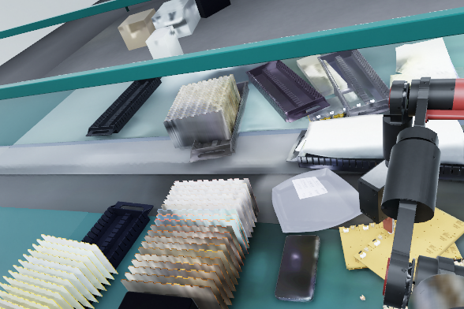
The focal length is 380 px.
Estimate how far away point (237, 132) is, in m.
1.230
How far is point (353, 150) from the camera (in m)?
0.969
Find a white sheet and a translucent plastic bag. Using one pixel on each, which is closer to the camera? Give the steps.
White sheet: at (350, 133), depth ≈ 101.0 cm
Translucent plastic bag: at (304, 193), depth ≈ 91.7 cm
Comparison: 91.7 < 101.0
Answer: translucent plastic bag
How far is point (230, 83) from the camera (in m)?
1.297
